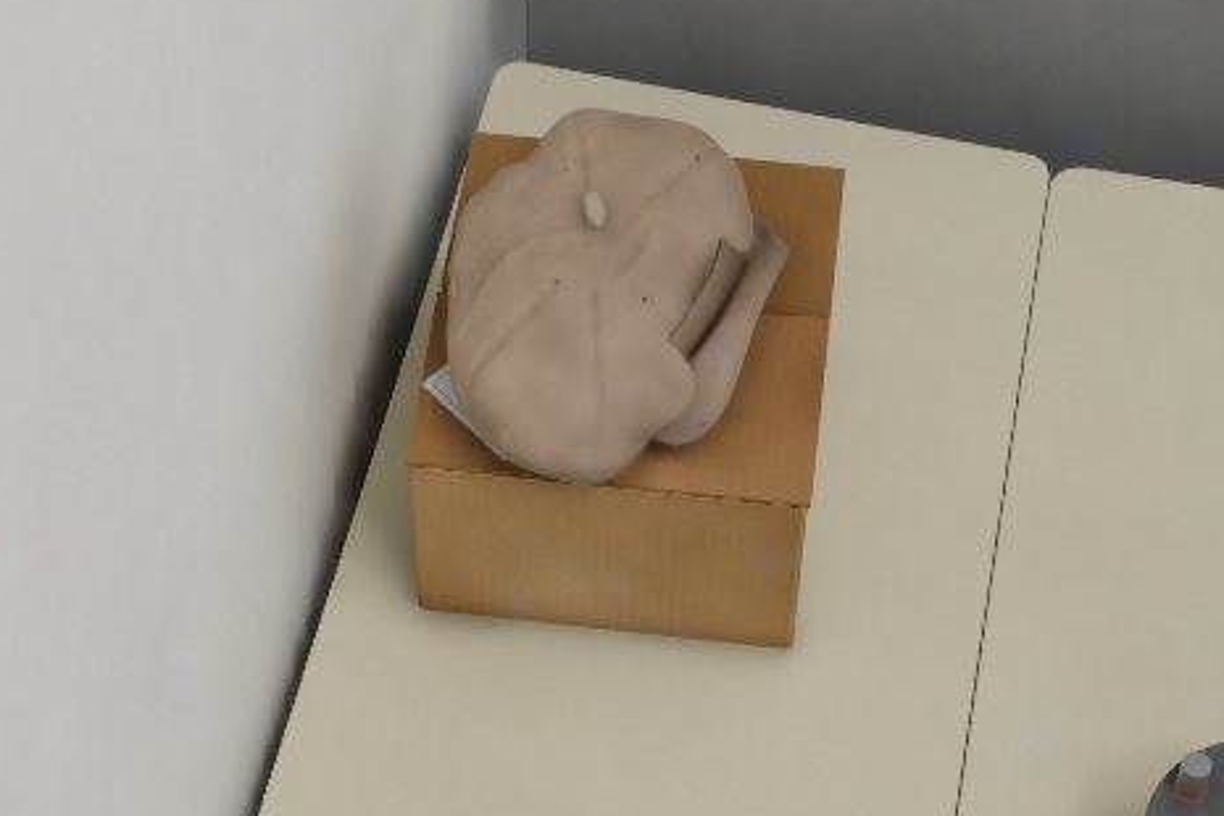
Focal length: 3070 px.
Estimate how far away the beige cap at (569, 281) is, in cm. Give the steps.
Physical span ≈ 17.6 cm
Endpoints: (455, 235), (745, 352)
Span in pixels = √((745 − 455)² + (352 − 235)²) = 313 px
Distance from the camera = focal length × physical span ÷ span in pixels = 3070 × 17.6 ÷ 313 = 172.6 cm
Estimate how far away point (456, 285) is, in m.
1.718
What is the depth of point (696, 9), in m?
2.126
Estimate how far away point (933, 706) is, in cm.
180.1
